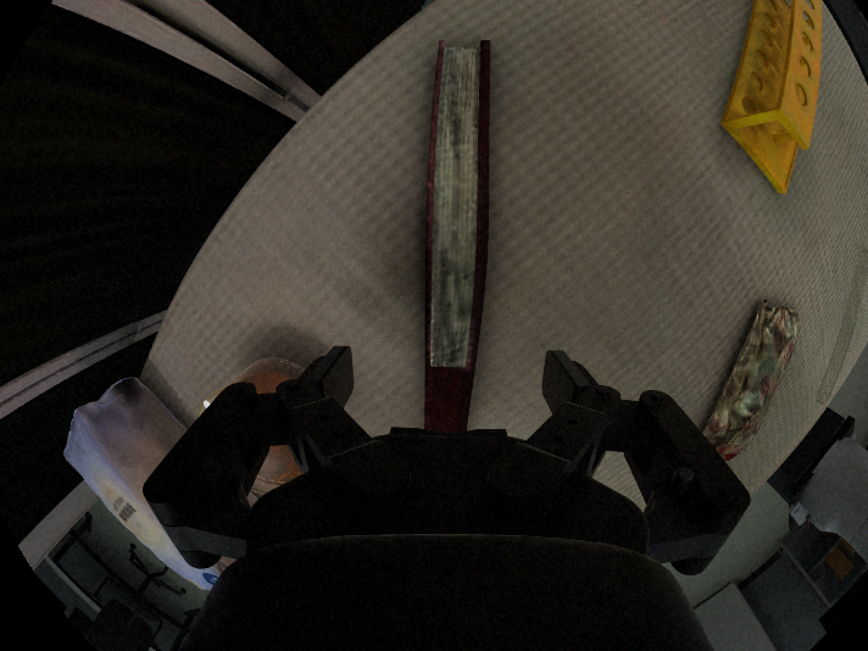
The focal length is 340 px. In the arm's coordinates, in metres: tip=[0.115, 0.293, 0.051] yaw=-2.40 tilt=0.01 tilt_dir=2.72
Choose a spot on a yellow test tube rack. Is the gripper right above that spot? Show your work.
Yellow test tube rack: pixel (774, 87)
Spot straight below the gripper: (448, 330)
Gap right in the image ≈ 0.277 m
Gap up in the image ≈ 0.212 m
Image right, in the arm's axes = (cos(yaw), sin(yaw)) = (cos(-2.40), sin(-2.40)) = (-0.737, -0.675)
Image up, in the arm's axes = (-sin(yaw), cos(yaw)) = (0.675, -0.737)
Move = gap right × image right + gap up × image up = 0.277 × (-0.737, -0.675) + 0.212 × (0.675, -0.737) = (-0.061, -0.343) m
New position = tip + move = (0.115, 0.293) + (-0.061, -0.343) = (0.054, -0.050) m
Distance to move = √((-0.061)² + (-0.343)²) = 0.348 m
Lined up (within 0.02 m)? 0.348 ≥ 0.02, so no
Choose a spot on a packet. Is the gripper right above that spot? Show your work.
Packet: pixel (757, 378)
Spot straight below the gripper: (448, 330)
Gap right in the image ≈ 0.264 m
Gap up in the image ≈ -0.044 m
Image right, in the arm's axes = (cos(yaw), sin(yaw)) = (cos(-2.40), sin(-2.40)) = (-0.737, -0.675)
Image up, in the arm's axes = (-sin(yaw), cos(yaw)) = (0.675, -0.737)
Move = gap right × image right + gap up × image up = 0.264 × (-0.737, -0.675) + (-0.044) × (0.675, -0.737) = (-0.224, -0.146) m
New position = tip + move = (0.115, 0.293) + (-0.224, -0.146) = (-0.109, 0.147) m
Distance to move = √((-0.224)² + (-0.146)²) = 0.267 m
Lined up (within 0.02 m)? 0.267 ≥ 0.02, so no
